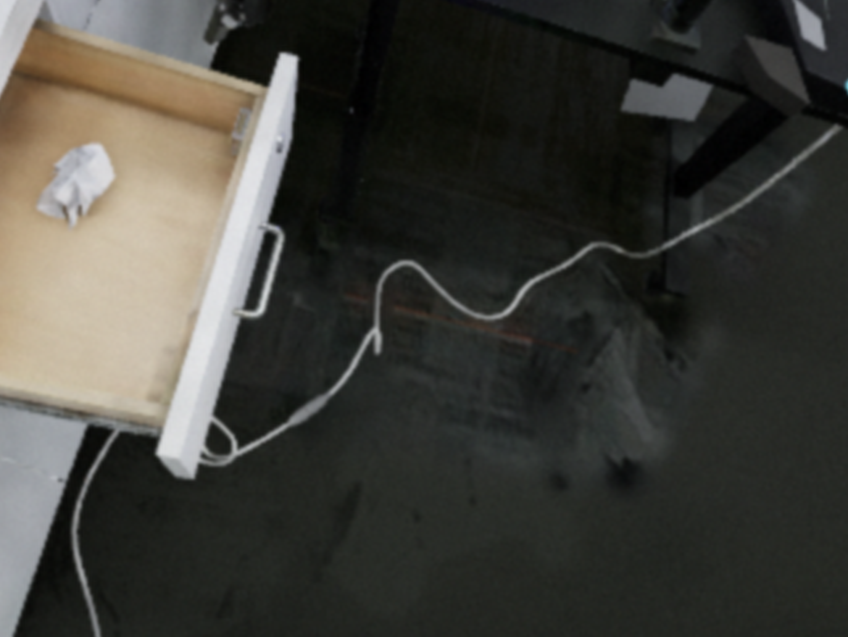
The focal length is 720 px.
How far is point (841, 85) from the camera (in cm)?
89.1
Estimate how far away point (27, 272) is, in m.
0.714
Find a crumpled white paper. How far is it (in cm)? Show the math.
Pixel: (93, 177)
Edge pixels: (47, 215), (103, 150)
Apparent span = sqrt((103 - 47)^2 + (215 - 150)^2) = 86 px
Real span ≈ 8.7 cm
Depth = focal length * real span / apparent span = 720 * 8.7 / 86 = 72.8 cm
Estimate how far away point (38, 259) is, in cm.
72.0
